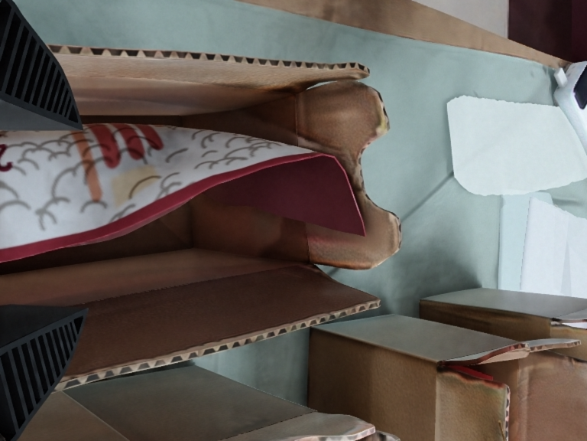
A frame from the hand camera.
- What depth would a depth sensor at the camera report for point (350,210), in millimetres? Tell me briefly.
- Close to 335 mm.
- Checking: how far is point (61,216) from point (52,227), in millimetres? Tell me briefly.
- Roughly 7 mm in a straight line.
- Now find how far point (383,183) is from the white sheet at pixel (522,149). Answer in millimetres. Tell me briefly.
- Looks like 224 mm.
